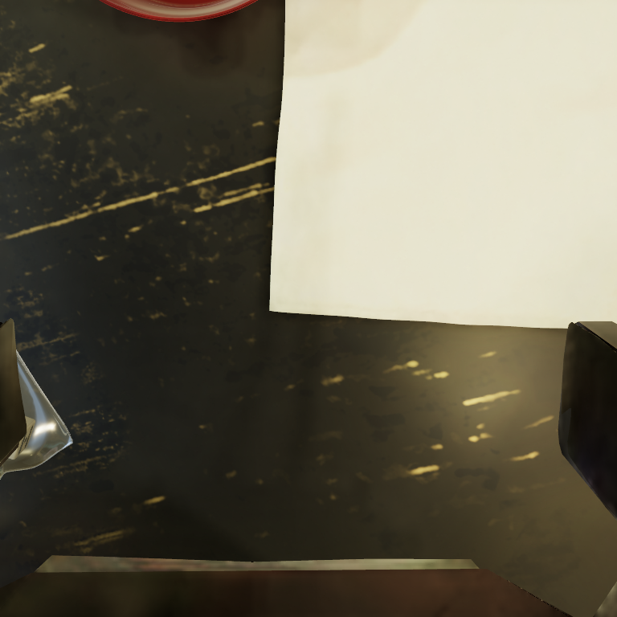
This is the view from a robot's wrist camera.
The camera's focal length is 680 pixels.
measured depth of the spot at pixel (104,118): 30.4 cm.
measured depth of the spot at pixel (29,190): 31.1 cm.
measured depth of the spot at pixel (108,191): 31.1 cm.
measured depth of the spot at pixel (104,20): 29.6 cm.
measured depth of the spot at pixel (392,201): 31.1 cm.
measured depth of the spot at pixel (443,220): 31.3 cm.
